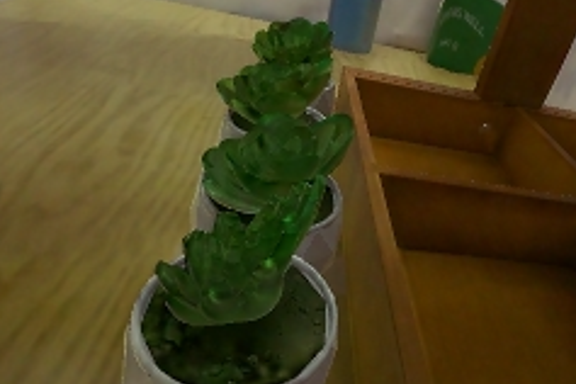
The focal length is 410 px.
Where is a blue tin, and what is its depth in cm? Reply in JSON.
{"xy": [356, 27], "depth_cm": 49.2}
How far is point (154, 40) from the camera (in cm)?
40.3
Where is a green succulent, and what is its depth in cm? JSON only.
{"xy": [227, 331], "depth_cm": 11.2}
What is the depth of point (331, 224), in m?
0.161
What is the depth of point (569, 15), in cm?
27.9
